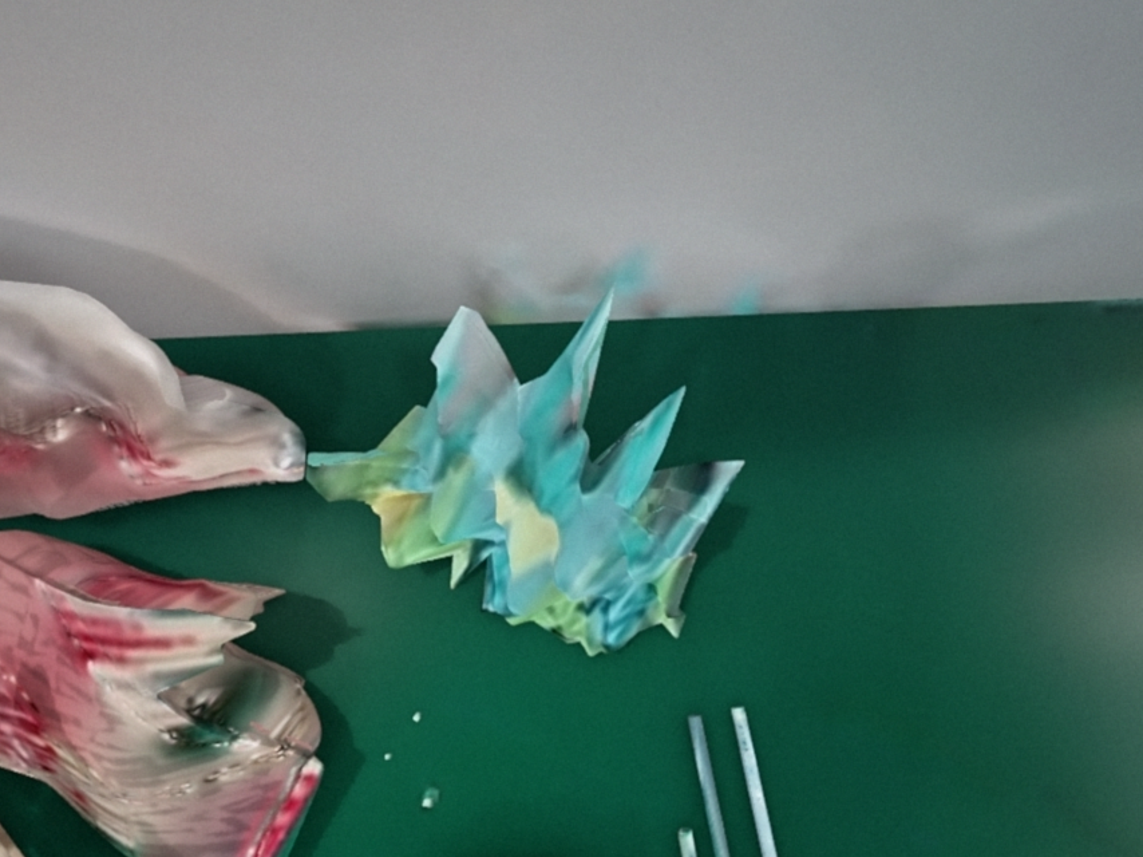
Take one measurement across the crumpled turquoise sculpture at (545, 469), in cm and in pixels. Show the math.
Real size ≈ 20.7 cm
Endpoints: (433, 353), (685, 613)
Apparent size = sqrt((685 - 433)^2 + (613 - 353)^2) = 362 px
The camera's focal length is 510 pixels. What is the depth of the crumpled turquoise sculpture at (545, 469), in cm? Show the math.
Distance from the camera = focal length * real size / apparent size = 510 * 20.7 / 362 = 29.2 cm
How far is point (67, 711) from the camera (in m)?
0.23
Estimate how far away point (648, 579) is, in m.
0.29
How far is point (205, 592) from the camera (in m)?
0.24
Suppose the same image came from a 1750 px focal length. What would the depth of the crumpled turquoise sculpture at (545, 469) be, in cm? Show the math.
Distance from the camera = focal length * real size / apparent size = 1750 * 20.7 / 362 = 100.1 cm
